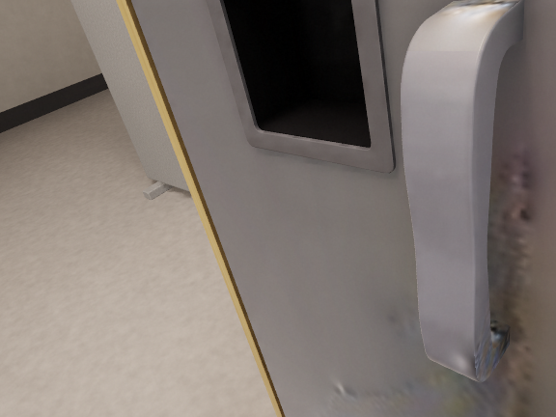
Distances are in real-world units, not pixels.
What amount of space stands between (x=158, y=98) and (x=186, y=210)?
3.608ft

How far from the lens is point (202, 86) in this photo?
0.299m

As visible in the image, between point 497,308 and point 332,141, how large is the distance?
11.8 cm

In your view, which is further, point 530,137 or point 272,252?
point 272,252

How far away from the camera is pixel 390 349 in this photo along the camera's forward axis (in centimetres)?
31.0

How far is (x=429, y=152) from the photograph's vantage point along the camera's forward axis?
15.4cm

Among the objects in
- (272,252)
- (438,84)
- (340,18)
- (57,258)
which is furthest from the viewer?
(57,258)

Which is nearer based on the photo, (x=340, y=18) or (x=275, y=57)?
(x=340, y=18)

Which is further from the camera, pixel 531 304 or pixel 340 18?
pixel 340 18

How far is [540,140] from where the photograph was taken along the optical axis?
0.167m

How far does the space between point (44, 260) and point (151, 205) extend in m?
0.337

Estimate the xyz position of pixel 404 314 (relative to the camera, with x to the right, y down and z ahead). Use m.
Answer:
(0.077, 0.064, 0.278)

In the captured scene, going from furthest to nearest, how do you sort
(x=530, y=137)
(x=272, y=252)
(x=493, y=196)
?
(x=272, y=252) → (x=493, y=196) → (x=530, y=137)

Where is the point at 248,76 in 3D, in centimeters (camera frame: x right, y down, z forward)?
(-1.7, -7.5, 26.7)

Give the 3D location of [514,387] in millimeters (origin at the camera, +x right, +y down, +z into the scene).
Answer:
(129, 97, 245)

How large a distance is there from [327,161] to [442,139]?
0.345 feet

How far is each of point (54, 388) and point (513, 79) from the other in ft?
3.321

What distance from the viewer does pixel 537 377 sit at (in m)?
0.230

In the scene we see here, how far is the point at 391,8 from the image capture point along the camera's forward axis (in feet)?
0.595

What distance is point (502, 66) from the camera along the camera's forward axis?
16.3 centimetres

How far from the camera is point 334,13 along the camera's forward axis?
0.848 feet

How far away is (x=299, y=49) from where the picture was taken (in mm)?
290

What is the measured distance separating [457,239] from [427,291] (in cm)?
3.4
